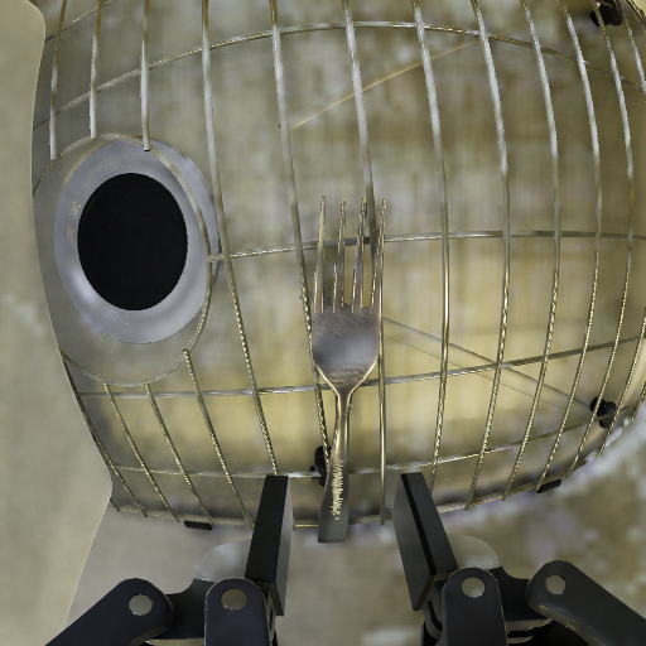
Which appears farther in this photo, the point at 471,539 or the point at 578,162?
the point at 578,162

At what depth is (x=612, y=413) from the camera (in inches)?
5.57

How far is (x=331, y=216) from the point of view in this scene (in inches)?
5.29

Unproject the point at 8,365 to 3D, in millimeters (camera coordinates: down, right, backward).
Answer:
(16, -122, -80)

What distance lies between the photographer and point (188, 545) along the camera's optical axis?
17.2cm

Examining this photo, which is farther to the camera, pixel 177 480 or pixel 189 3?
pixel 177 480

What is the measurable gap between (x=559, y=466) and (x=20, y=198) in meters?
0.353

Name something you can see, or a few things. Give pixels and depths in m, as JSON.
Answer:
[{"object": "steel fork", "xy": [350, 366], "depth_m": 0.118}, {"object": "wire grid", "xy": [322, 461], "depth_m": 0.153}]

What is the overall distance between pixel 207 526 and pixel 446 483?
0.522ft

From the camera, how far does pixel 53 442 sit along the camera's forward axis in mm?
101

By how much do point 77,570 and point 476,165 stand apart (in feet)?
0.896

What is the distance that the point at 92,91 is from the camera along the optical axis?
0.276 feet

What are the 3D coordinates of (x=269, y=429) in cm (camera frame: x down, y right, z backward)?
(6.0, -3.0, -17.0)

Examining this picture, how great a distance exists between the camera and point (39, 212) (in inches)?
5.14

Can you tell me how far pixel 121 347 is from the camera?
161 mm

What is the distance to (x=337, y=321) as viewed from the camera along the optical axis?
0.383 feet

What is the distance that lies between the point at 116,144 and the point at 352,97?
11.9cm

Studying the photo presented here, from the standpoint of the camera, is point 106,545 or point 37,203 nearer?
point 37,203
